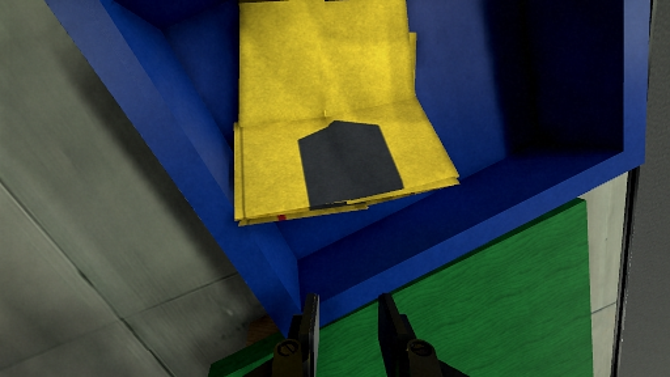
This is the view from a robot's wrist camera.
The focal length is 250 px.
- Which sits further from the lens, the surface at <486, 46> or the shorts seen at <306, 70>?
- the surface at <486, 46>
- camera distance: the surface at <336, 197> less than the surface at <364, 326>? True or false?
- true
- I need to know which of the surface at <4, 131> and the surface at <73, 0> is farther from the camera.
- the surface at <4, 131>
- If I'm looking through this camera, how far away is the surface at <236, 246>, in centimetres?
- 17.4 centimetres
